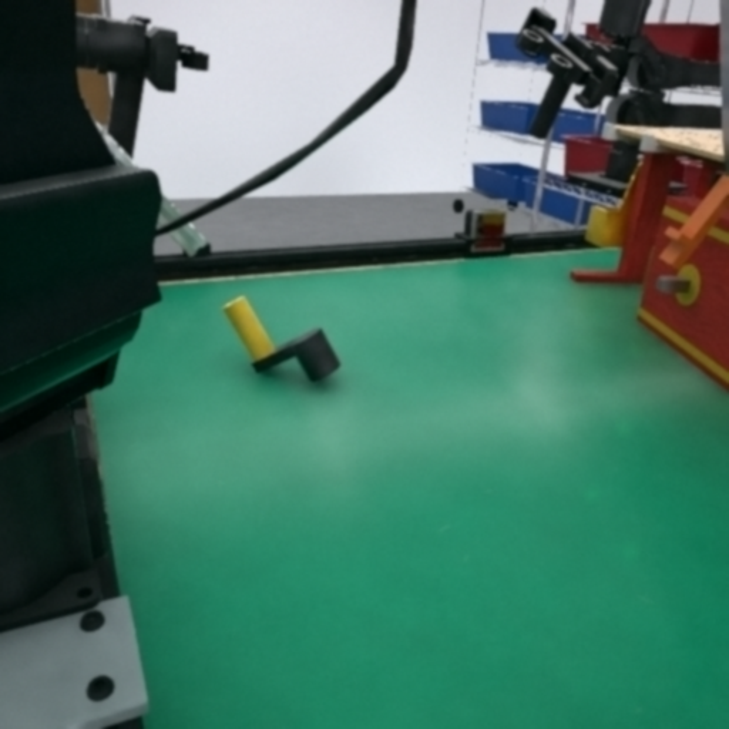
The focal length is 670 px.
the yellow tip box seen at (610, 222) depth value = 64.7 centimeters
excess range of the crank seen at (312, 355) relative to the spot at (701, 598) = 13.6 centimeters
nearest pick (the polka board seen at (701, 140), the spot at (607, 476)) = the spot at (607, 476)
the spot at (446, 372) depth estimate = 45.3 centimeters
Distance (the polka board seen at (701, 140), the spot at (701, 598)) = 39.1 centimeters
